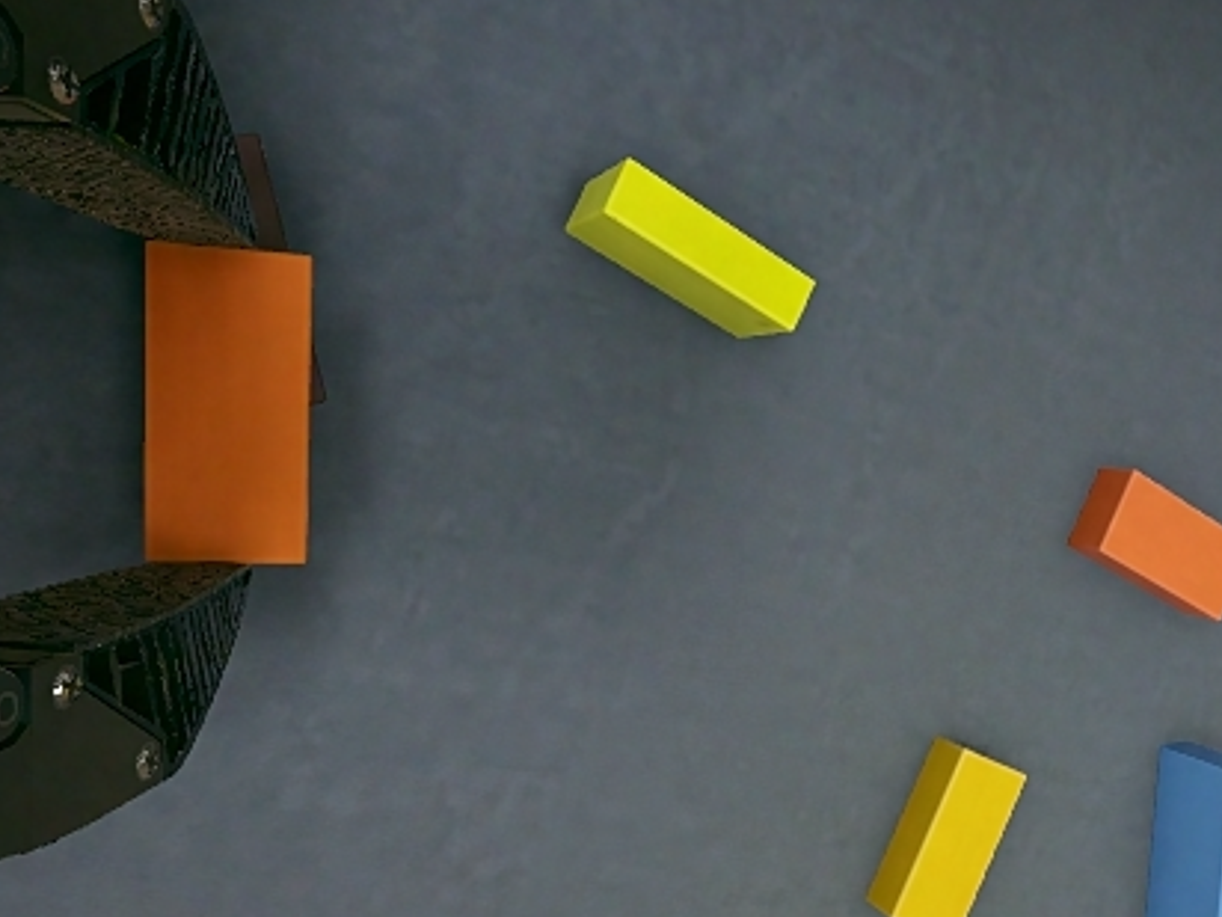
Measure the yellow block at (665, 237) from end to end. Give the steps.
Actual size ≈ 6.2 cm
Opposite edges: (584, 187), (797, 318)
Size in pixels = √((797 - 584)² + (318 - 187)²) = 250 px
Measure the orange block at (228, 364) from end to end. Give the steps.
Actual size ≈ 5.7 cm
Opposite edges: (228, 247), (228, 563)
Size in pixels = 563 - 247 = 316 px
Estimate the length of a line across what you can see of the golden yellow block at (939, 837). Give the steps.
Actual size ≈ 3.1 cm
Opposite edges: (899, 820), (990, 860)
Size in pixels = √((990 - 899)² + (860 - 820)²) = 99 px
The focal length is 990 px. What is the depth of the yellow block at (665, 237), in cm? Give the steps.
Depth = focal length · actual size / size in pixels = 990 · 6.2 / 250 = 24.6 cm
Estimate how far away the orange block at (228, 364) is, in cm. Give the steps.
Depth = focal length · actual size / size in pixels = 990 · 5.7 / 316 = 17.9 cm
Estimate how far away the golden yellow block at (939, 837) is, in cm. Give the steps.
Depth = focal length · actual size / size in pixels = 990 · 3.1 / 99 = 31.0 cm
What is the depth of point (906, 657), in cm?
30.9
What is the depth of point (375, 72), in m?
0.231
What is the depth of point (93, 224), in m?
0.216
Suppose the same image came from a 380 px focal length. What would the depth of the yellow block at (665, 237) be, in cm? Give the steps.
Depth = focal length · actual size / size in pixels = 380 · 6.2 / 250 = 9.4 cm
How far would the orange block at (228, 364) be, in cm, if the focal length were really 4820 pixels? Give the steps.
Depth = focal length · actual size / size in pixels = 4820 · 5.7 / 316 = 86.9 cm
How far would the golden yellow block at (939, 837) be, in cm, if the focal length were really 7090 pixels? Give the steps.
Depth = focal length · actual size / size in pixels = 7090 · 3.1 / 99 = 222.0 cm
